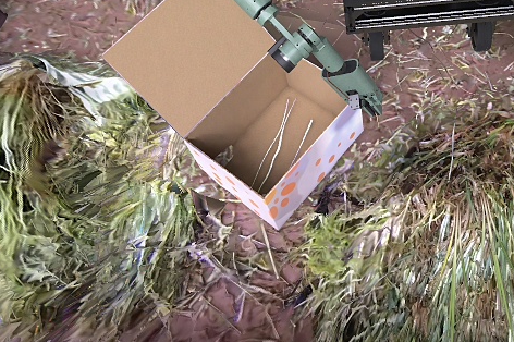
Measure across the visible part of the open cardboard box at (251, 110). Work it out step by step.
Real size: about 70.2 cm
Endpoints: (146, 16), (325, 175)
Apparent size = sqrt((325 - 146)^2 + (175 - 16)^2) = 239 px
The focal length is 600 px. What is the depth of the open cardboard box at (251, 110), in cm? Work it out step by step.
Distance = focal length * real size / apparent size = 600 * 70.2 / 239 = 176.2 cm
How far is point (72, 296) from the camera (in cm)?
171.6
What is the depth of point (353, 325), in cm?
153.8
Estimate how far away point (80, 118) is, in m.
1.93
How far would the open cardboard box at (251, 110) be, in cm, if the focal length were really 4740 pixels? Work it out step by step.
Distance = focal length * real size / apparent size = 4740 * 70.2 / 239 = 1392.3 cm
